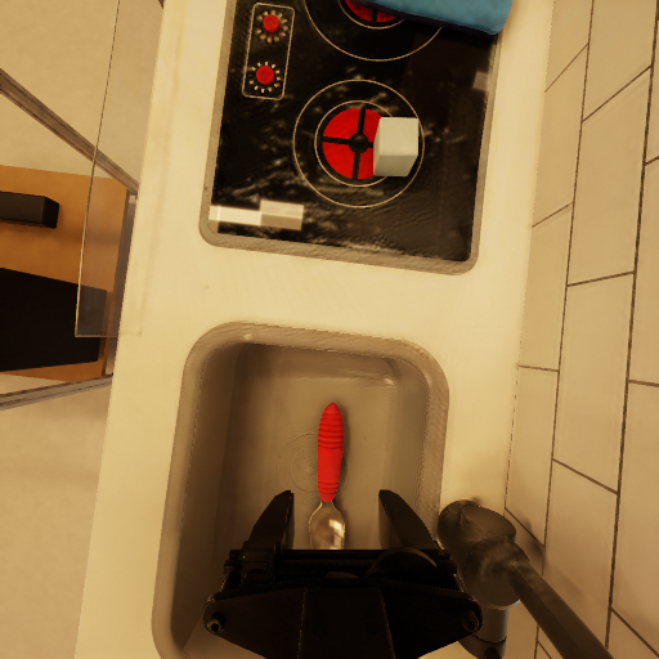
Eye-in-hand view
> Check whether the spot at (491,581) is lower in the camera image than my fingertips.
Yes
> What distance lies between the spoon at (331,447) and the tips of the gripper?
Approximately 78 millimetres
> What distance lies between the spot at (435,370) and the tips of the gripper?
Approximately 108 millimetres
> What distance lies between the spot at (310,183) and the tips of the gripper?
Approximately 210 millimetres
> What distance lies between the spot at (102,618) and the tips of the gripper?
Approximately 182 millimetres
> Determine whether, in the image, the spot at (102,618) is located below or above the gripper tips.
Below
